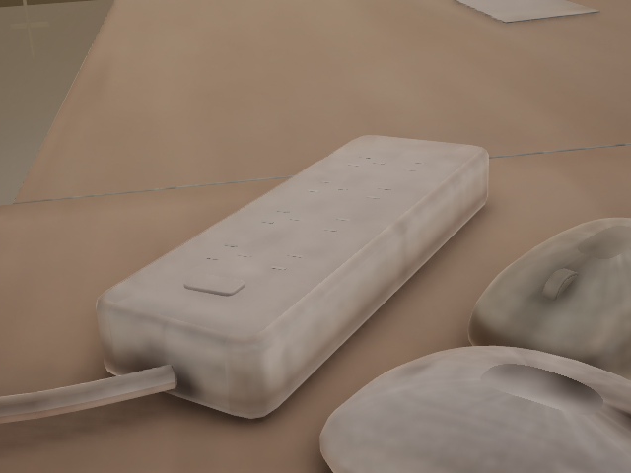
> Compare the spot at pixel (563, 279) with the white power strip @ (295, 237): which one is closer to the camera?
The spot at pixel (563, 279)
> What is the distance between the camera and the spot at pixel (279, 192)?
44 cm
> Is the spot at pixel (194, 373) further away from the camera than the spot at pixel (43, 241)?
No
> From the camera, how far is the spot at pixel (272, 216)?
41 cm
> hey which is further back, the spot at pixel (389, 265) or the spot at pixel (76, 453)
The spot at pixel (389, 265)
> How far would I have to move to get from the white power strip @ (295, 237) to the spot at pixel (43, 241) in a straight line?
16 cm
